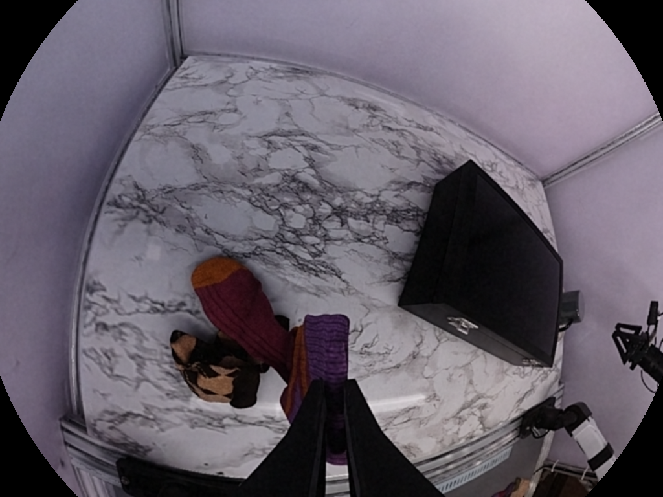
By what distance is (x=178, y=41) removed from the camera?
31.0cm

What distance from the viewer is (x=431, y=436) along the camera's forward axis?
29.7 centimetres

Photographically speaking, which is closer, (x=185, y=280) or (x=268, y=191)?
(x=185, y=280)

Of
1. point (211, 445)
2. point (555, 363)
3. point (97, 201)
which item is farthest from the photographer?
point (555, 363)

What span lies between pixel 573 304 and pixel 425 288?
51.6 cm

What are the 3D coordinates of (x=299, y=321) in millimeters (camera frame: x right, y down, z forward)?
(-40, 91, 291)

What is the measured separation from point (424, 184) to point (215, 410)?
0.478 metres

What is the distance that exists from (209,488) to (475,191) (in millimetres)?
556

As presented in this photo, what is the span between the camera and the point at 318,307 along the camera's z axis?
11.92 inches

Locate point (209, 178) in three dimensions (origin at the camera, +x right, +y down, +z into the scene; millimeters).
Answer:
(-168, -96, 300)

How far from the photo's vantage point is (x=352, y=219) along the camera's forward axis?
0.348 meters

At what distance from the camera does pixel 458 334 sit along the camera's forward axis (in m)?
0.333

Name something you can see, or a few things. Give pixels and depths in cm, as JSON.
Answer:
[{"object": "black display box", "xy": [479, 238], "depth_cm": 29.1}]

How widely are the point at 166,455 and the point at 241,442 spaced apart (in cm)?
11.6

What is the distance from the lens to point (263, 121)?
34.7cm

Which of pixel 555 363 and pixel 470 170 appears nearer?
pixel 470 170

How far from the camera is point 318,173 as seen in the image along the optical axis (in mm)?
351

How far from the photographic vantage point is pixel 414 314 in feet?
1.109
